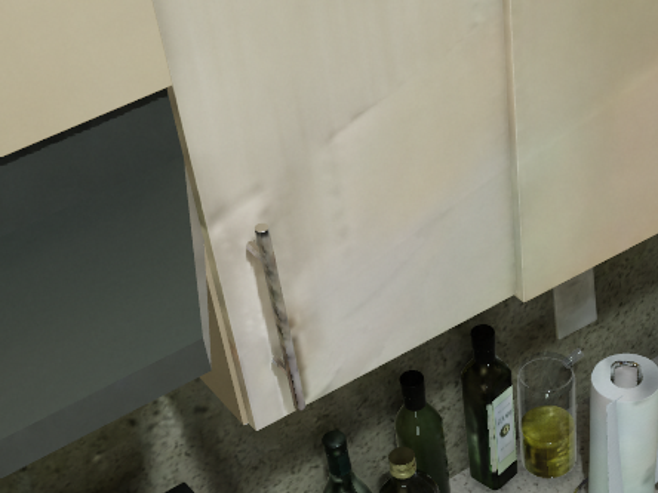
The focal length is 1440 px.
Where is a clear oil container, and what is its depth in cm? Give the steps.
Location: (541, 400)
Edge pixels: (518, 410), (574, 414)
Span in the image = √((574 − 518)² + (414 − 410)²) = 56 px
Actual span ≈ 7.7 cm
Depth = focal length × actual span ÷ span in the image = 1440 × 7.7 ÷ 56 = 198.0 cm
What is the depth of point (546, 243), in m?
1.404
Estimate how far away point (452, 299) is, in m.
1.386
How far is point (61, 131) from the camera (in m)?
0.998
